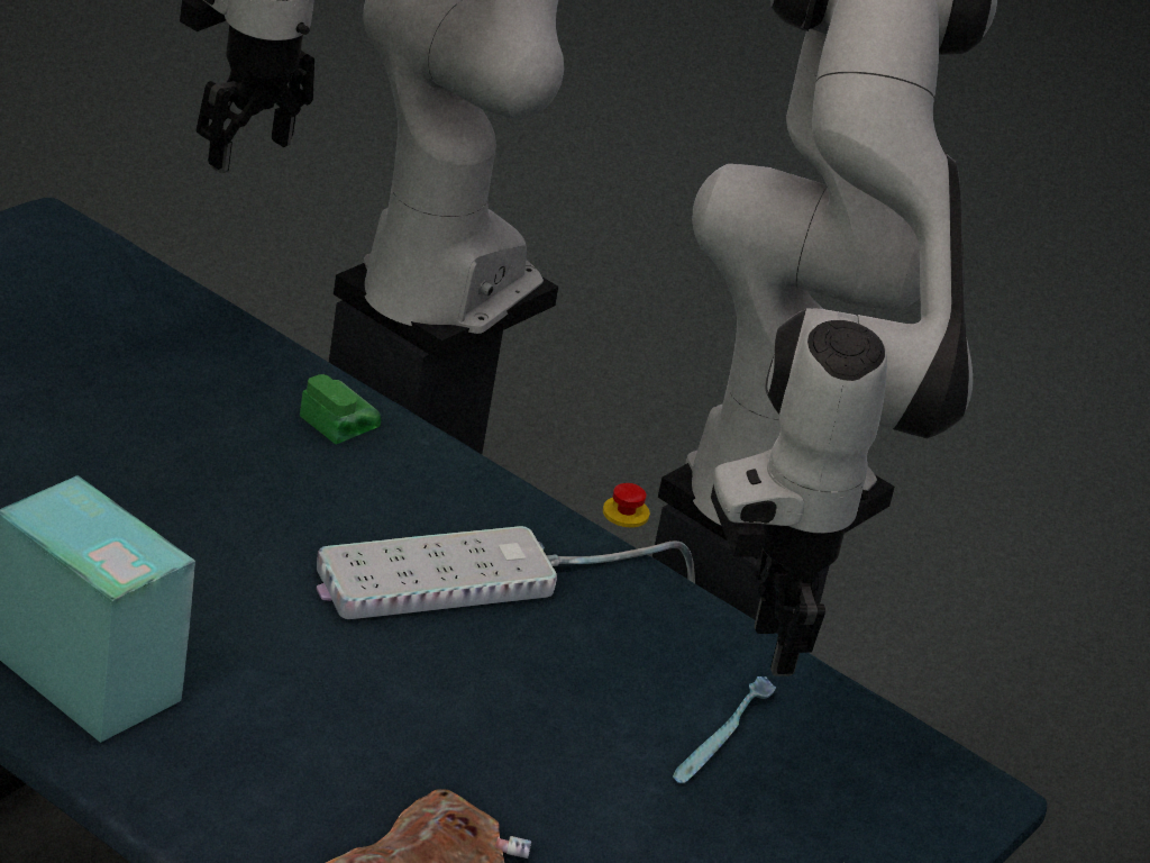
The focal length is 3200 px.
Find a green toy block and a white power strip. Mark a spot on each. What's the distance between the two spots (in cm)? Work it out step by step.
Green toy block: at (321, 399), depth ≈ 346.5 cm
White power strip: at (436, 575), depth ≈ 325.4 cm
Difference in the image plane ≈ 22.5 cm
Depth difference = 346.5 − 325.4 = 21.1 cm
Distance = √(difference in the image plane² + depth difference²) = √(22.5² + 21.1²) = 30.8 cm
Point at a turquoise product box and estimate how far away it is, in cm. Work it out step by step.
Pixel: (63, 561)
Edges: (97, 489), (97, 740)
Apparent size = 740 − 489 = 251 px
True size ≈ 23.9 cm
Depth = focal length × true size ÷ apparent size = 3200 × 23.9 ÷ 251 = 304.7 cm
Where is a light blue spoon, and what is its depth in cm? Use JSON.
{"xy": [760, 691], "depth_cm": 321.7}
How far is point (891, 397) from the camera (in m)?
2.876
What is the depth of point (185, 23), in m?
3.253
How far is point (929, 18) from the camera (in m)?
2.935
